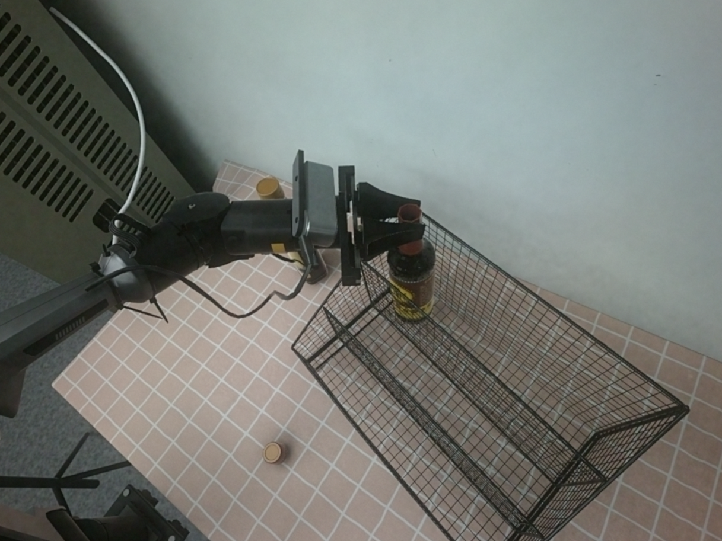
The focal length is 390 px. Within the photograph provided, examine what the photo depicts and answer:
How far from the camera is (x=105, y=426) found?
2.136 feet

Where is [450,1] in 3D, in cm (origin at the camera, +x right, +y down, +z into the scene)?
(8.3, -24.8, 35.8)

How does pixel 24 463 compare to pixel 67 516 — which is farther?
pixel 24 463

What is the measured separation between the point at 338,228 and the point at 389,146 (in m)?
0.24

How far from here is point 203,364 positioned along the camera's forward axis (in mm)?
679

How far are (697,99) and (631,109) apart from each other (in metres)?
0.04

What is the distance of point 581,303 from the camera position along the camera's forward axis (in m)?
0.62

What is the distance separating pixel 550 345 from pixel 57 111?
88.1 cm

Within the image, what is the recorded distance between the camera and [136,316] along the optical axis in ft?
2.45

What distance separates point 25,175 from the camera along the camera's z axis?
2.115 feet

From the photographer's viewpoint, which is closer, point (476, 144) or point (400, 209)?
point (400, 209)

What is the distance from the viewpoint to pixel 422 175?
58.5 cm

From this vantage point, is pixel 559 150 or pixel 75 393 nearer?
pixel 559 150

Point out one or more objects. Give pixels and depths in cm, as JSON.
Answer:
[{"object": "black wire rack", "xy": [683, 409], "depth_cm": 33.8}]

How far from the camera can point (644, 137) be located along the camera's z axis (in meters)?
0.36

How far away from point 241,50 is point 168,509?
1370 mm

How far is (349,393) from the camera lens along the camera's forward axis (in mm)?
617

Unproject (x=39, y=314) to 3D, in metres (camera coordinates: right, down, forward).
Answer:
(-0.242, 0.033, 0.294)
